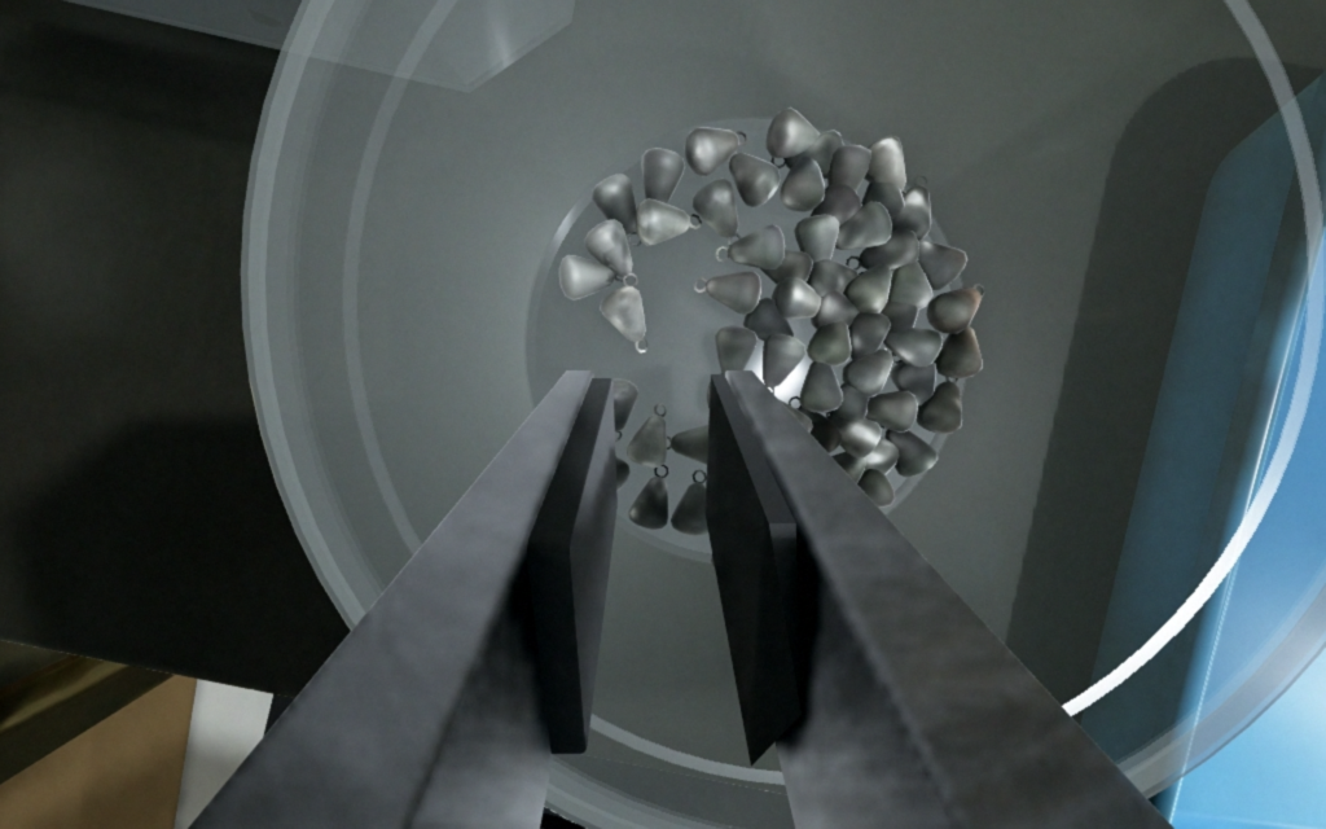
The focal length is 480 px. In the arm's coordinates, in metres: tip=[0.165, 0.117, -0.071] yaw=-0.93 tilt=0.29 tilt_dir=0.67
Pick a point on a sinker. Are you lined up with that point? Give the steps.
Sinker: pixel (699, 143)
Spot straight below the gripper: (659, 426)
Offset right in the image ≈ 0.008 m
Offset up in the image ≈ 0.056 m
Image right, in the arm's axes = (cos(yaw), sin(yaw)) = (cos(-0.93), sin(-0.93)) = (0.598, -0.802)
Image up, in the arm's axes = (-sin(yaw), cos(yaw)) = (0.802, 0.598)
Move = offset right × image right + offset up × image up = 0.008 × (0.598, -0.802) + 0.056 × (0.802, 0.598) = (0.050, 0.027) m
Goal = tip + move = (0.165, 0.117) + (0.050, 0.027) = (0.215, 0.144) m
Length of the move = √(0.050² + 0.027²) = 0.057 m
Lined up (within 0.02 m)? 0.057 ≥ 0.02, so no
